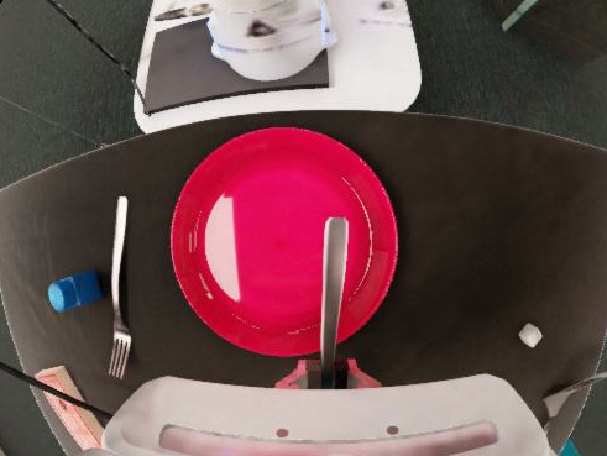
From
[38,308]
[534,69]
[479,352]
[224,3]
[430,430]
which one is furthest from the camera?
[534,69]

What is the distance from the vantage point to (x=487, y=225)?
0.725ft

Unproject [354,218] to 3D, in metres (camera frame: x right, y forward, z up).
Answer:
(0.042, 0.226, 0.008)

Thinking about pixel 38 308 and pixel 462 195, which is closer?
pixel 462 195

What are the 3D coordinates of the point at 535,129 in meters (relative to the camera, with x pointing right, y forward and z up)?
(0.841, 0.725, 0.388)

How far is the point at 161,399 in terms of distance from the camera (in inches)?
4.12

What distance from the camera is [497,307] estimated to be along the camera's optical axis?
0.223 meters

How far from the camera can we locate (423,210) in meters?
0.225

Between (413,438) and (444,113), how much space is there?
90.0 cm

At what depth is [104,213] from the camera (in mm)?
244

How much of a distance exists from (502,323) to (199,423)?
284 mm

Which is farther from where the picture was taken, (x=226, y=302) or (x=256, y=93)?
(x=256, y=93)

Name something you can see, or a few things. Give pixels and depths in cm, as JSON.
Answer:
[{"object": "silver fork", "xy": [116, 262], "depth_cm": 23.8}, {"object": "small blue block", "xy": [72, 297], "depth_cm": 20.5}, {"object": "silver spoon", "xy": [331, 278], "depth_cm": 16.8}]

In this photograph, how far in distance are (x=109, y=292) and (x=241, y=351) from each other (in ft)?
0.533

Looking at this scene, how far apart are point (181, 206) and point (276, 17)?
21.7 centimetres

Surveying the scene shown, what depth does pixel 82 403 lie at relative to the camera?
0.103 m

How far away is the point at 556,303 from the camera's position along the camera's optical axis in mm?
217

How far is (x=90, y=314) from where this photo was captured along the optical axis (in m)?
0.252
